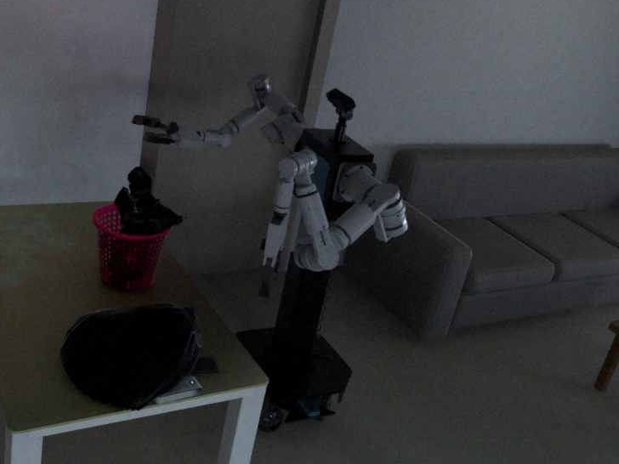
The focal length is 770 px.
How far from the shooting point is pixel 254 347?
350.5cm

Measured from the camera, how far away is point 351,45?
168.02 inches

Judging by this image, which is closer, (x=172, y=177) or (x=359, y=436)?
(x=359, y=436)

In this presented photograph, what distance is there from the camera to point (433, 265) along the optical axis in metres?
4.187

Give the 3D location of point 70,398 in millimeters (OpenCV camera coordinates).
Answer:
(-686, 480, 2212)

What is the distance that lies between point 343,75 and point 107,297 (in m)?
2.155

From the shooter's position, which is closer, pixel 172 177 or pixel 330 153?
pixel 330 153

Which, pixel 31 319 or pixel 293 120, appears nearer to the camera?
pixel 31 319

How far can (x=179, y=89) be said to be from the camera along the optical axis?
12.903 feet

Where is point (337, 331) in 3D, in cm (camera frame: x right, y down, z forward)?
(15.3, 54.9, 427.2)

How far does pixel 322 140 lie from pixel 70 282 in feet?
3.555

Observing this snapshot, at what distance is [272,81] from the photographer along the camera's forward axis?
4187mm

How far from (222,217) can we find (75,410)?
2.341 m

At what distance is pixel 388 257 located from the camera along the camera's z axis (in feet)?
14.821

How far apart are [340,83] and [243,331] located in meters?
1.580

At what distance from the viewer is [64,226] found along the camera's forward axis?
3.148 meters

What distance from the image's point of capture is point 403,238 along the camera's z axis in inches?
172.75
